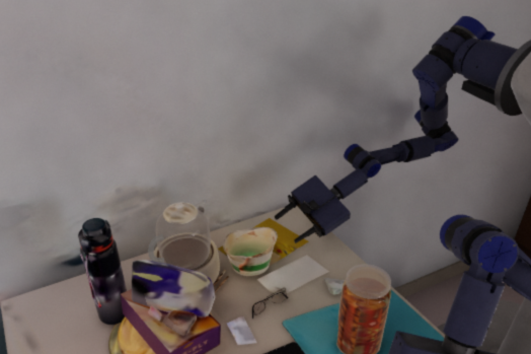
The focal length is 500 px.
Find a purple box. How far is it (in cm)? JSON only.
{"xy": [173, 351], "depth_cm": 104.3}
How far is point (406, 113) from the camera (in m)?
1.641
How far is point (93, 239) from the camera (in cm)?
109.1
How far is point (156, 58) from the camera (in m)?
1.183
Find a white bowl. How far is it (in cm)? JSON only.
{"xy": [258, 243], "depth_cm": 141.0}
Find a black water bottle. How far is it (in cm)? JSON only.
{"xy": [93, 237], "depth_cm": 109.1}
